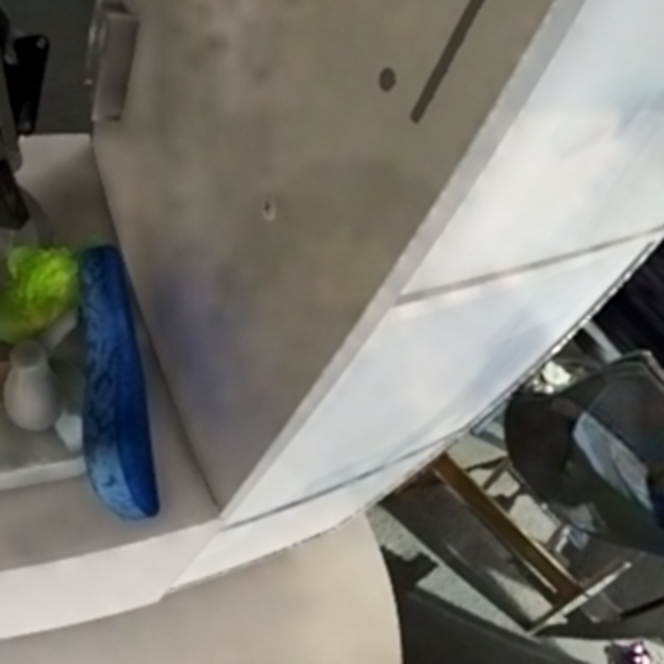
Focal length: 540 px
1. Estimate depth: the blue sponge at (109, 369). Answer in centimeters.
20.7 cm
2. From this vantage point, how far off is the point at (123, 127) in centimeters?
28.2 cm
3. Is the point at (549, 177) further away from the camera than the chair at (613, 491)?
no
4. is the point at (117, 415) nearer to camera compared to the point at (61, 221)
yes
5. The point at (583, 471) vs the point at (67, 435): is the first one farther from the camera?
yes
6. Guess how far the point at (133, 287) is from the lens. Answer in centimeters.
30.6 cm
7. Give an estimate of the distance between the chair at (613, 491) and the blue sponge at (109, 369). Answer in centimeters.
120.2 cm
